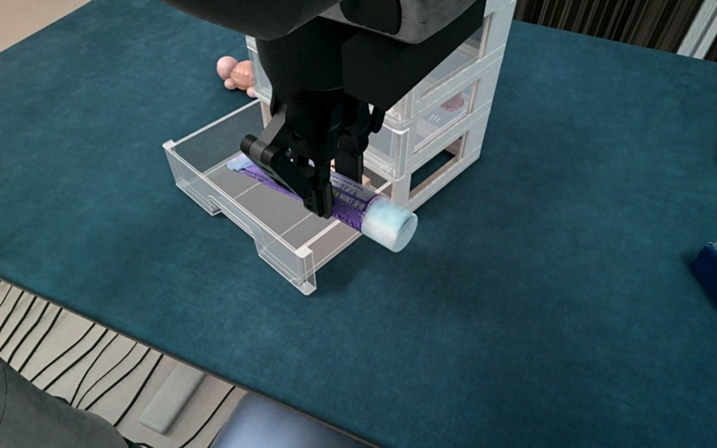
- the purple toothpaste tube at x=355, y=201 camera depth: 0.373 meters
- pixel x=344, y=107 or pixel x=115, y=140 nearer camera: Pixel x=344, y=107
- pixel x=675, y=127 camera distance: 0.644 meters
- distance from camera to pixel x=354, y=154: 0.379 meters
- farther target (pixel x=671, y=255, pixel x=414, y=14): Pixel x=671, y=255
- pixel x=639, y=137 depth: 0.630 meters
